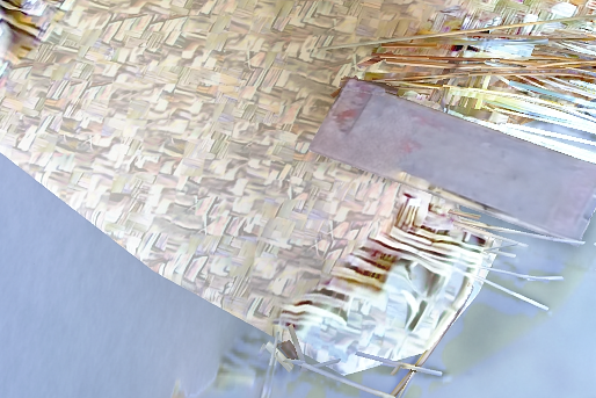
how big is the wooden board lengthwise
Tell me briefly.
Best guess, 2 ft.
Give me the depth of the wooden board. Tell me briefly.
It's about 13 ft away.
